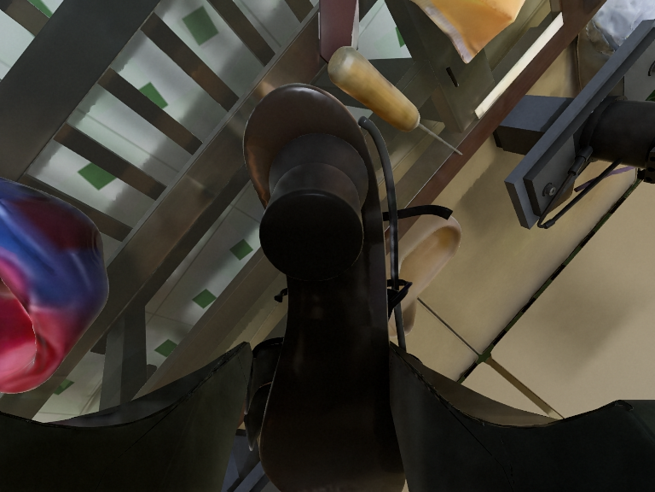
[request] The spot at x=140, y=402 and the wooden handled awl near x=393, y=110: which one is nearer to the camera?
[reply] the spot at x=140, y=402
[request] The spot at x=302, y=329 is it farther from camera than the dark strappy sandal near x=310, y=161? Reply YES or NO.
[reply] YES
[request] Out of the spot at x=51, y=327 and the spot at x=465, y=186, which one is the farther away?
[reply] the spot at x=465, y=186
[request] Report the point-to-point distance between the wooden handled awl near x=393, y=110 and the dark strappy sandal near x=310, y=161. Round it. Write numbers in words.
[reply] six inches
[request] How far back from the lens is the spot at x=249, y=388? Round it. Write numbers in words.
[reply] six inches
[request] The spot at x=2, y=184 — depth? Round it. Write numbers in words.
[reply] five inches
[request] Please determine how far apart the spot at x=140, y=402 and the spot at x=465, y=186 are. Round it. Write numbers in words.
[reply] nineteen inches
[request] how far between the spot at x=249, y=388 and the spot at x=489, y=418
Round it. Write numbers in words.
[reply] four inches
